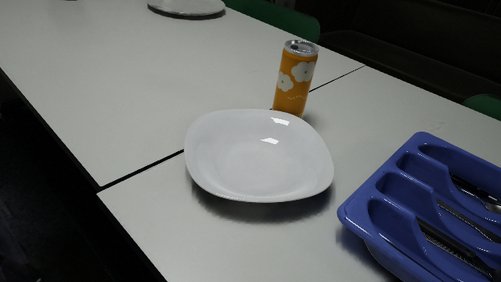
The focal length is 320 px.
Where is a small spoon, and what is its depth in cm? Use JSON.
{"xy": [492, 209], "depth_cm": 46.8}
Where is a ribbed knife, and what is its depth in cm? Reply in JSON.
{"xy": [495, 236], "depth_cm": 42.2}
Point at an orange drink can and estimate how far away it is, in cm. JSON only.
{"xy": [300, 70], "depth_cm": 49.9}
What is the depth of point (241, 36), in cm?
93.9
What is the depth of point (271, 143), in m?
0.528
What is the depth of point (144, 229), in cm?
37.6
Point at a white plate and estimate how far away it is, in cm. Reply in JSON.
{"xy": [251, 148], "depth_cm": 51.5}
